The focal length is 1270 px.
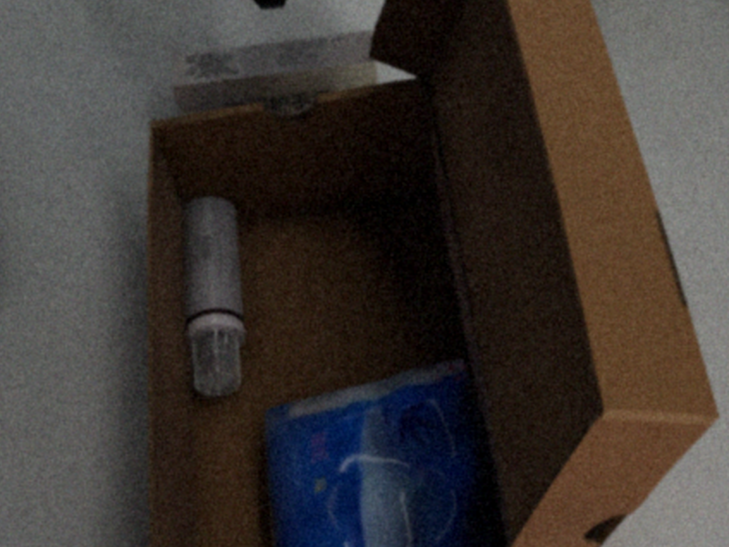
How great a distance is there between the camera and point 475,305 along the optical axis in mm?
583

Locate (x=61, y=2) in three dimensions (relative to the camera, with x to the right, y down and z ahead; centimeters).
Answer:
(-21.0, -18.8, 87.6)

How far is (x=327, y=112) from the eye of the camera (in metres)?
0.679

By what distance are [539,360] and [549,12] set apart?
138mm

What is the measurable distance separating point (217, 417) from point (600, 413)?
0.327 meters

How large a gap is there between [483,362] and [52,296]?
0.282 m

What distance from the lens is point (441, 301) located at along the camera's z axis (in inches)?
27.38

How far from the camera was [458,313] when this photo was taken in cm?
69.0

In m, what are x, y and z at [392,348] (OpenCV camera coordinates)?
(0.015, 0.039, 0.682)

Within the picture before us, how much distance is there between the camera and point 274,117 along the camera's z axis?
0.682 m

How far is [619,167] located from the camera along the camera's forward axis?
445mm

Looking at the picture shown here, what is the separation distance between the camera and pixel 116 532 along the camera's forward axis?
0.644m

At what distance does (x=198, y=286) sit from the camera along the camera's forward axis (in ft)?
2.240
